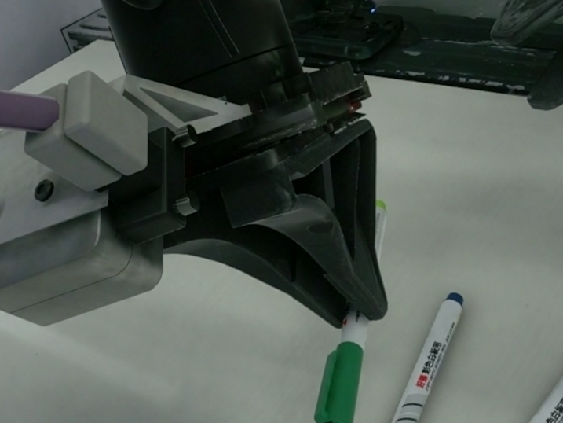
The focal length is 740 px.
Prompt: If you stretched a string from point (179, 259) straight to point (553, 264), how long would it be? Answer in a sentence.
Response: The direct distance between point (179, 259) and point (553, 264) works out to 226mm.

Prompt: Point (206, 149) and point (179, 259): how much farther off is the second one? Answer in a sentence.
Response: From the viewpoint, point (179, 259) is farther than point (206, 149) by approximately 261mm.

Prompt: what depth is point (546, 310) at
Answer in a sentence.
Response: The distance from the camera to point (546, 310) is 385mm.

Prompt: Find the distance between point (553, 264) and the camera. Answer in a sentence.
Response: Point (553, 264) lies at roughly 412mm from the camera.

